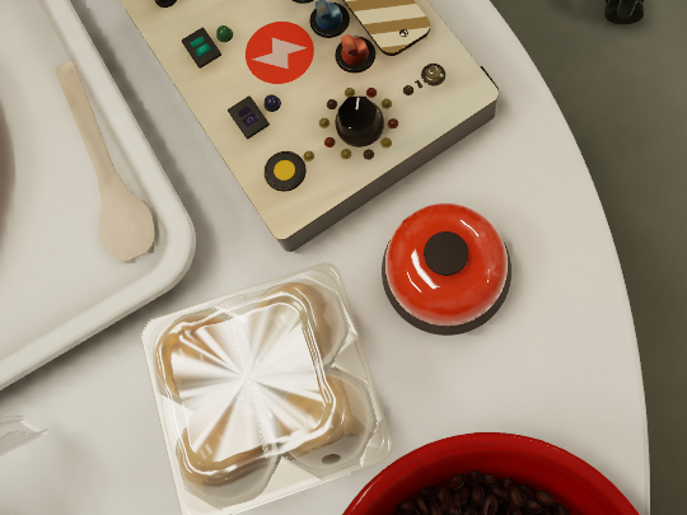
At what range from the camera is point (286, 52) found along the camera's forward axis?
1.653 ft

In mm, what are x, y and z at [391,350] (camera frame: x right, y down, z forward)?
(26, 50, 488)

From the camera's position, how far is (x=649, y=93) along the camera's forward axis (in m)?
1.26

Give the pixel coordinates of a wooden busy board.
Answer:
[276, 1]

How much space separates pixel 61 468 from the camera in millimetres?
494

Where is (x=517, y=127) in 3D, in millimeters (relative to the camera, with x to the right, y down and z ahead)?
(102, -76, 508)

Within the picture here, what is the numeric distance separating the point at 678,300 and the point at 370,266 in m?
0.82

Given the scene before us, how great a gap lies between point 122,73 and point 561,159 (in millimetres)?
271

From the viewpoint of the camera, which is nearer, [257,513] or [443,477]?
[443,477]

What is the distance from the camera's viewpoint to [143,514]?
19.05 inches

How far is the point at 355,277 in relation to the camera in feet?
1.64

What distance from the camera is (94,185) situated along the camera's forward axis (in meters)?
0.52

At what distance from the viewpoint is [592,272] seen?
1.589 feet

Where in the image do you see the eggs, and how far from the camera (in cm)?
[299,398], 41.8 cm

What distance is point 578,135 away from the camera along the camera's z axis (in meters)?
1.26

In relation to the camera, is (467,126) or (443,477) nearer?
(443,477)

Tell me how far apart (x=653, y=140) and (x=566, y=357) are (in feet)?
2.83

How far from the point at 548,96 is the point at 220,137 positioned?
0.19m

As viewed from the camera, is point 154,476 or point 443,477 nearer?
point 443,477
